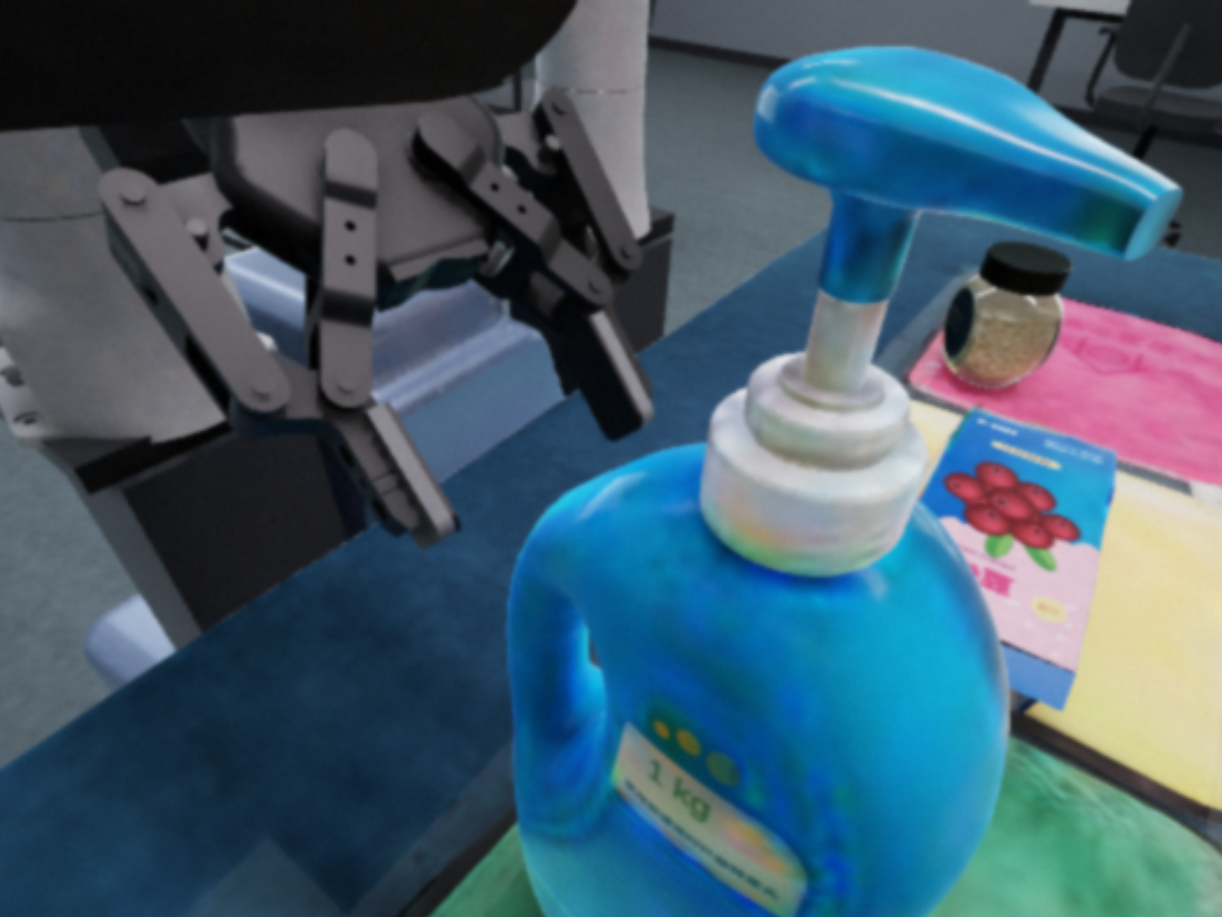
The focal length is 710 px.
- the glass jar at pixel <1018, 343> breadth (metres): 0.094
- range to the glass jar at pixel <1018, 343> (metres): 0.566
